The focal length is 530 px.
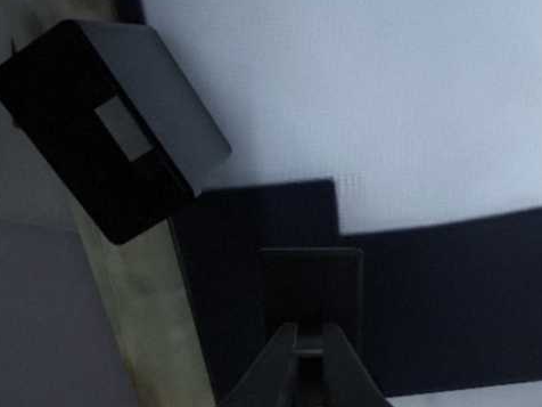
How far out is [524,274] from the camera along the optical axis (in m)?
0.168

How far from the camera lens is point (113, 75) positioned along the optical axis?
111 millimetres

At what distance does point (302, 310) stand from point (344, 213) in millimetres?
59

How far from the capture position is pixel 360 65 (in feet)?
0.508

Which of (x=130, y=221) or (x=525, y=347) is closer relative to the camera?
(x=130, y=221)

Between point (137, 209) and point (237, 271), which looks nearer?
point (137, 209)

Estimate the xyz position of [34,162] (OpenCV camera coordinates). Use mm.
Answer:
(-296, -50, 707)

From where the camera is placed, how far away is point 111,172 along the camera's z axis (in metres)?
0.136

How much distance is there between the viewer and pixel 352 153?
16.2 centimetres

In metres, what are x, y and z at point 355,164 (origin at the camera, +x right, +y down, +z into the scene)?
(0.026, -0.012, 0.163)

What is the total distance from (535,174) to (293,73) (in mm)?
80

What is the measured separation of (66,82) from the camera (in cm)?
14.1

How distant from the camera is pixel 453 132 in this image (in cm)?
15.7

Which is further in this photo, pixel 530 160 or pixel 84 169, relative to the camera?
pixel 530 160

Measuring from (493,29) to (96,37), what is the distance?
0.344 ft

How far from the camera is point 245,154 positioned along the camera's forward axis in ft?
0.542
